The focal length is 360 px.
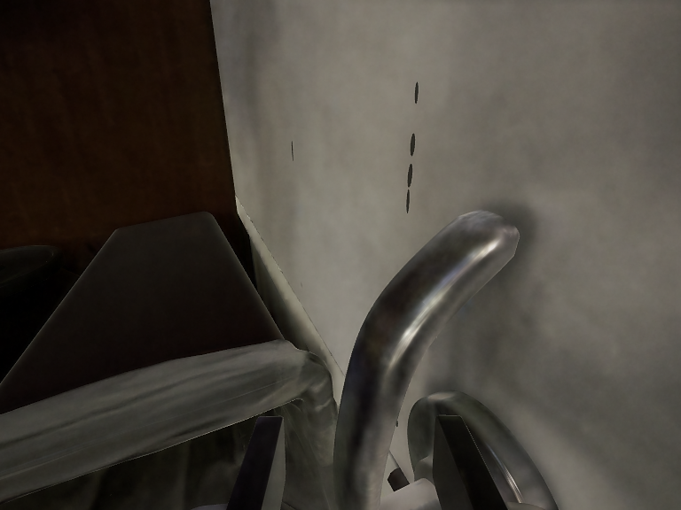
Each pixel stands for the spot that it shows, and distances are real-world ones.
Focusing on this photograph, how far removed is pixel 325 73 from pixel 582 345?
0.743 ft

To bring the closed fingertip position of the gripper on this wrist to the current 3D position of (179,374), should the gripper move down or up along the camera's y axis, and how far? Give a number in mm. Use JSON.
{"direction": "down", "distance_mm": 62}

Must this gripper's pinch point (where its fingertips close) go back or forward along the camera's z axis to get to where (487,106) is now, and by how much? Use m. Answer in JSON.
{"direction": "forward", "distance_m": 0.019}

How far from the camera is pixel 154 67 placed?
2.565 ft

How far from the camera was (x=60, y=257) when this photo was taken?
2.432 ft

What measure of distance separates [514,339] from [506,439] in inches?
1.59

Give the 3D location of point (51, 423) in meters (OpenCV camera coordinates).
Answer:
(-0.249, 0.146, 0.312)

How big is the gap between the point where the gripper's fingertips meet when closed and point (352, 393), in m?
0.013

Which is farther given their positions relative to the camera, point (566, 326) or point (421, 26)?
point (421, 26)

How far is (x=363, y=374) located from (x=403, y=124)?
122mm

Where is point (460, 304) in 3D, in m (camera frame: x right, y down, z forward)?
(0.032, 0.013, 0.096)

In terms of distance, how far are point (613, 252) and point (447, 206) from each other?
6.8 centimetres

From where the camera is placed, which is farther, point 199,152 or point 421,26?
point 199,152

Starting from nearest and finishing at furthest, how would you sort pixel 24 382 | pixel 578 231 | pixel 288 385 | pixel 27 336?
pixel 578 231 → pixel 288 385 → pixel 24 382 → pixel 27 336

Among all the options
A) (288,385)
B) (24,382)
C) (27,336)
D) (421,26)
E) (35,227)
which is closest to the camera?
(421,26)

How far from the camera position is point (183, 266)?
63.0cm

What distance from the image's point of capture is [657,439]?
0.092 meters

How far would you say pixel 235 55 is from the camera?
1.917 feet

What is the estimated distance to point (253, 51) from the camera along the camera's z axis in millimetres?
457

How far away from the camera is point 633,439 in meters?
0.098

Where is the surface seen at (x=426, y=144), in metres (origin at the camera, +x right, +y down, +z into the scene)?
(0.038, -0.049, 0.160)

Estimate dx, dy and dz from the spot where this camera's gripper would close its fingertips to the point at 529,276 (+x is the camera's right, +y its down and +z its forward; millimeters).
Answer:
(58, -48, 14)

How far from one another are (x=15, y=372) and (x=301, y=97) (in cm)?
44.7

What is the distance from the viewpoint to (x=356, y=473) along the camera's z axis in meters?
0.110

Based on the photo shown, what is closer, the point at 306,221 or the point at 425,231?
the point at 425,231

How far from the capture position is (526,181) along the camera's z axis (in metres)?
0.115

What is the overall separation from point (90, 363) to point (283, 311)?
288 millimetres
